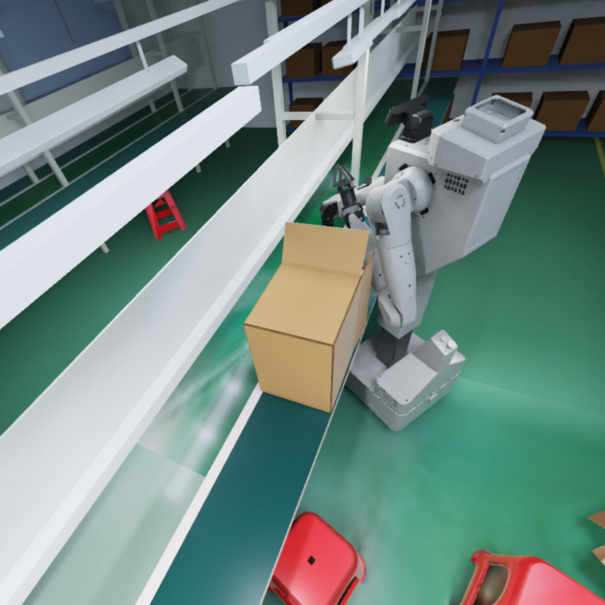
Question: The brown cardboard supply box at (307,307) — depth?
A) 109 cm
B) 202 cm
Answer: A

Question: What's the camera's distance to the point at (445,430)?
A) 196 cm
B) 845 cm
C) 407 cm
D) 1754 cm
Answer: A

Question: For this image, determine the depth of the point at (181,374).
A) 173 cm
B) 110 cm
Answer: B

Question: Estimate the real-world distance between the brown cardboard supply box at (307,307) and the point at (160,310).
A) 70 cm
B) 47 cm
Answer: B

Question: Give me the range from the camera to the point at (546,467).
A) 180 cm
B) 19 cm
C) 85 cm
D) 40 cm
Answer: A

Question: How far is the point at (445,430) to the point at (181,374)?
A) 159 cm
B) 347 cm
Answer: A

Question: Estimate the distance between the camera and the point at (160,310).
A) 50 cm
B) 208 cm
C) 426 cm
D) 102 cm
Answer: D

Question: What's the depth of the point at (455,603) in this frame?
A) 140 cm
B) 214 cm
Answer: A

